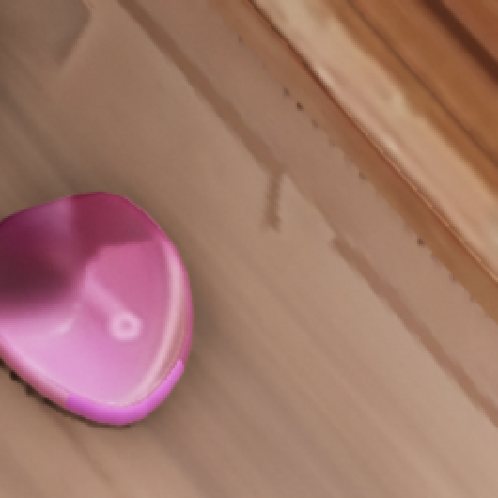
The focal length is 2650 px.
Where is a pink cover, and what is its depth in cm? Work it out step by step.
Location: (55, 282)
Opposite edges: (24, 379), (155, 222)
Span in pixels = sqrt((155 - 24)^2 + (379 - 222)^2) = 204 px
True span: about 3.7 cm
Depth = focal length * true span / span in pixels = 2650 * 3.7 / 204 = 48.1 cm
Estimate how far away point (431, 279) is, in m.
0.495
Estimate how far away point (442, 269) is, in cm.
49.6
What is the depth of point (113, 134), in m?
0.503
